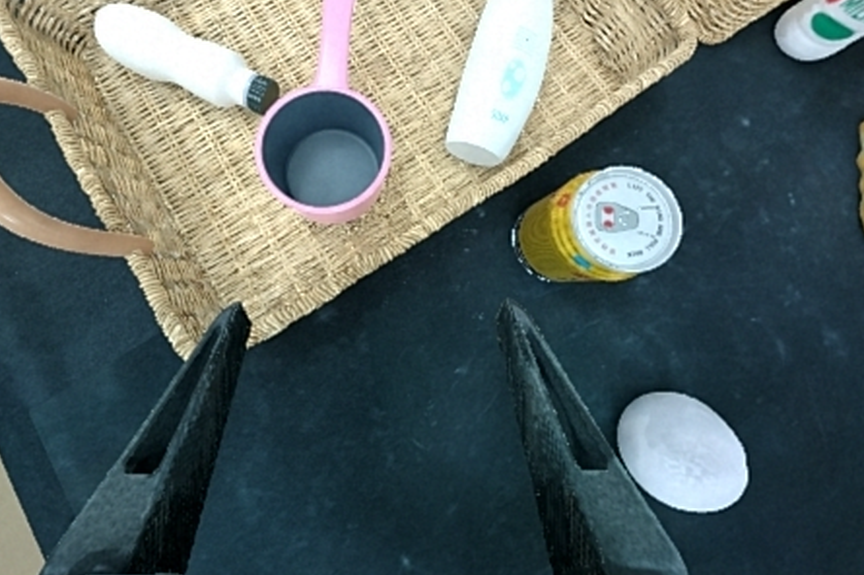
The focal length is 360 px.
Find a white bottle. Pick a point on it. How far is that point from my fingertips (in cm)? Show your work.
Where the fingertips would meet: pixel (373, 316), depth ≈ 12.6 cm
White bottle: pixel (494, 65), depth ≈ 24.5 cm
Forward = object depth − fingertip depth = 24.5 − 12.6 = 11.9 cm
Right of the fingertips ≈ 8.0 cm
Down from the fingertips ≈ -14.6 cm
Straight-line distance = √(forward² + right² + down²) = √(11.9² + 8.0² + (-14.6)²) = 20.5 cm
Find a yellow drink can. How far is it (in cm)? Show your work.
Pixel: (587, 243)
Edges: (594, 171), (599, 279)
Size in pixels = √((599 − 594)² + (279 − 171)²) = 108 px
Actual size ≈ 6.0 cm
Distance = focal length × actual size ÷ size in pixels = 360 × 6.0 ÷ 108 = 20.0 cm
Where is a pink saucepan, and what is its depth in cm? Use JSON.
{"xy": [311, 164], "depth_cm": 27.0}
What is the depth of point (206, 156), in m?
0.273
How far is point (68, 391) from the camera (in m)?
0.251
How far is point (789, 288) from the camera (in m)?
0.273
